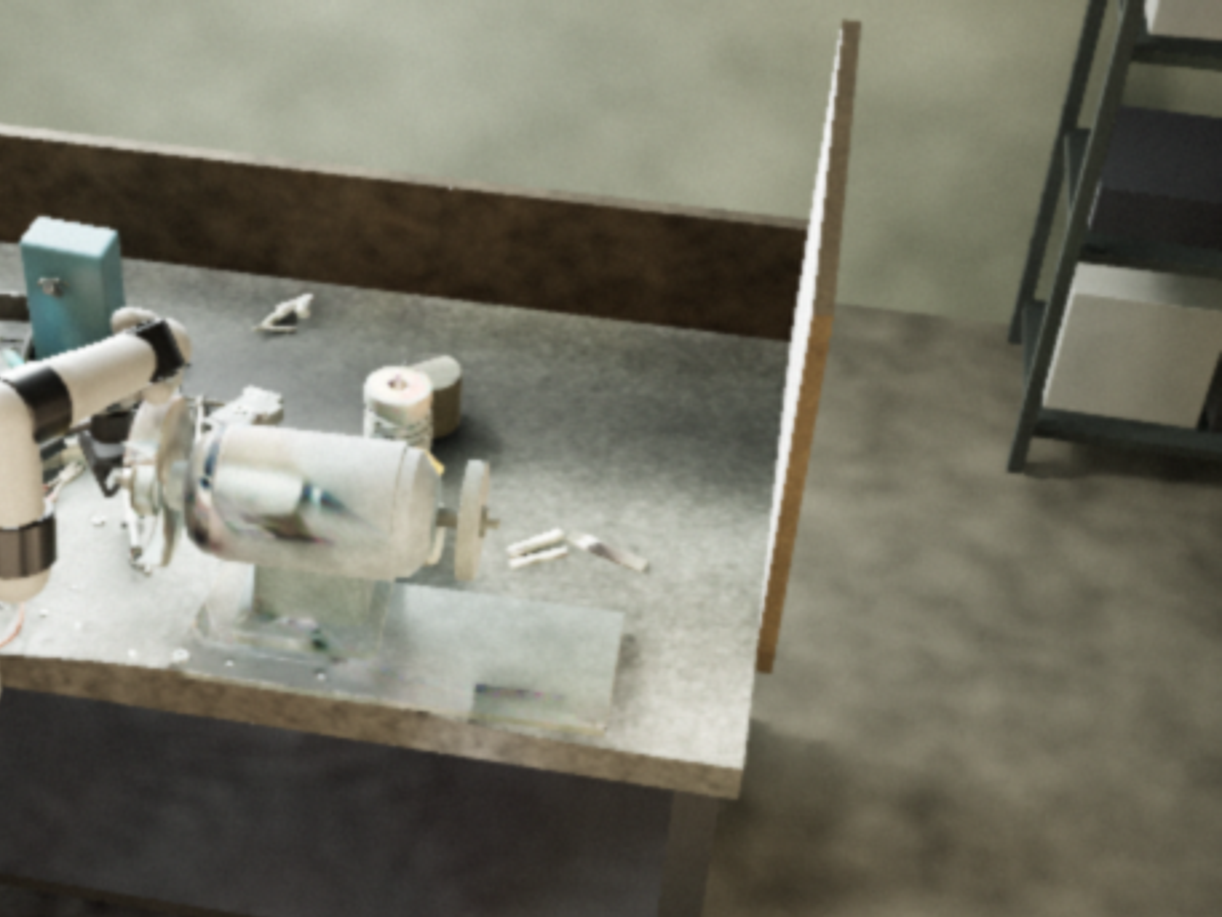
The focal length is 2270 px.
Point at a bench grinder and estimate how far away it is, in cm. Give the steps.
Pixel: (290, 514)
Opposite edges: (351, 700), (388, 441)
Apparent size = √((388 − 351)² + (700 − 441)²) = 262 px
Physical size ≈ 33.3 cm
Distance from the camera = focal length × physical size ÷ apparent size = 2270 × 33.3 ÷ 262 = 288.5 cm
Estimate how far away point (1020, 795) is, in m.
3.83
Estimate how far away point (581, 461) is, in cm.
323.7
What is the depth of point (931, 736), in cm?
392.3
